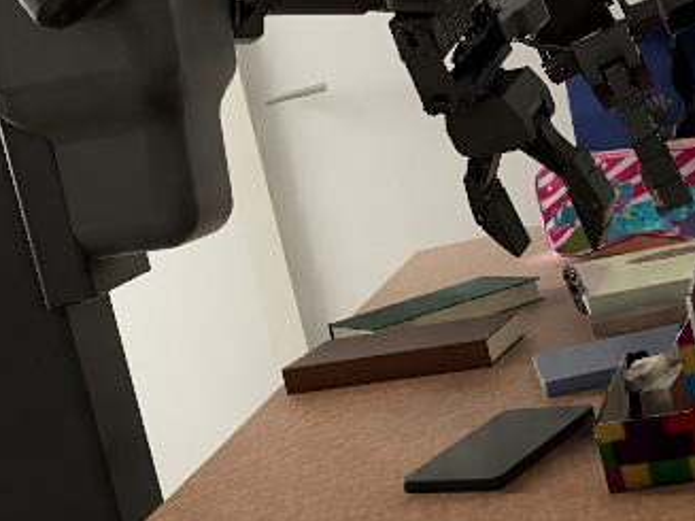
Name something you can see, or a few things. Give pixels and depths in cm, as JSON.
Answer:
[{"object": "exercise book", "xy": [630, 320], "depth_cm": 118.3}, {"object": "black phone", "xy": [526, 445], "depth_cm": 87.6}, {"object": "ledger", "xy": [345, 358], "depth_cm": 122.0}]

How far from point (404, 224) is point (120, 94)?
1336mm

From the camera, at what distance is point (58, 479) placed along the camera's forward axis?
4.856 ft

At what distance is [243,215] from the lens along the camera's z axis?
267.3cm

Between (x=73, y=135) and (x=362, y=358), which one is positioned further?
(x=73, y=135)

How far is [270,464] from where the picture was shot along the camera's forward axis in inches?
39.82

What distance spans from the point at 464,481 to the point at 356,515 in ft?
0.227

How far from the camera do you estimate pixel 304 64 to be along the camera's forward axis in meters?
2.624

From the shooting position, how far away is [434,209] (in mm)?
2619

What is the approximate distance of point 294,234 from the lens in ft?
8.804

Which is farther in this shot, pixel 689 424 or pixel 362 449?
pixel 362 449

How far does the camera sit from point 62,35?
1339 mm

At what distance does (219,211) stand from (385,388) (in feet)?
1.238

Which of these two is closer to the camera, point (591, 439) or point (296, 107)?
point (591, 439)

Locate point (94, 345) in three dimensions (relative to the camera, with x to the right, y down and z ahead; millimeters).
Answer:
(-283, 95, 1510)

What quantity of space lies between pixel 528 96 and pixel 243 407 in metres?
1.654

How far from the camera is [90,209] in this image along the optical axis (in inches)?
55.16

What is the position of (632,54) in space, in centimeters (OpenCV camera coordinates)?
(27.4, -20.0, 135.9)
